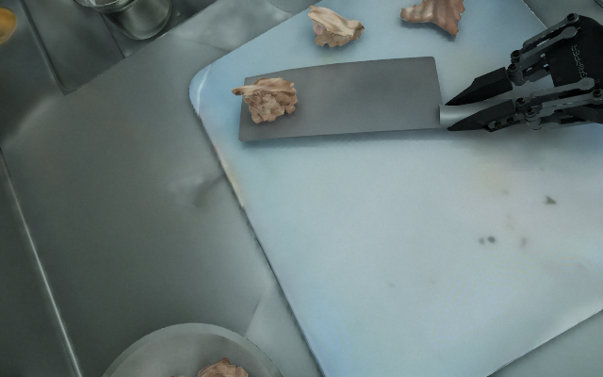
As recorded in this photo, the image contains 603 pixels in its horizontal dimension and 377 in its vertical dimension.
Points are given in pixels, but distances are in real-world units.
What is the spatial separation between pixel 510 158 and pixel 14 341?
47.8cm

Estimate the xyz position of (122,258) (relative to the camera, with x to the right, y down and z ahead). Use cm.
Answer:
(-18.7, 7.3, 42.9)

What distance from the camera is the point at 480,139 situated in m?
0.392

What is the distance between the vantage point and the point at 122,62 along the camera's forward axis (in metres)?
0.495

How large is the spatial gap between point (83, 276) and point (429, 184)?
366 mm

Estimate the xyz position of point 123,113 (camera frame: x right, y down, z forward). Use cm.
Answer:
(-20.6, -8.7, 47.6)

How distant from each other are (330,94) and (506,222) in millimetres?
207

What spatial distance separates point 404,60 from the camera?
425 millimetres

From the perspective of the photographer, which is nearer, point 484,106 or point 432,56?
point 484,106

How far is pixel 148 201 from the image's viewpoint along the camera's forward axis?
1.448ft

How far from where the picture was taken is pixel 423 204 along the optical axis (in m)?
0.384

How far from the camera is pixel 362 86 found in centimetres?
41.8

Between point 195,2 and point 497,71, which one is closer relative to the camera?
point 497,71

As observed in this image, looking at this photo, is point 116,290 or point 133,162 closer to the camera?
point 116,290

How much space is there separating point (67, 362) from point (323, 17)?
42.6cm

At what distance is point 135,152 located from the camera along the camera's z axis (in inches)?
18.10

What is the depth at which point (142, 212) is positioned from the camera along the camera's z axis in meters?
0.439
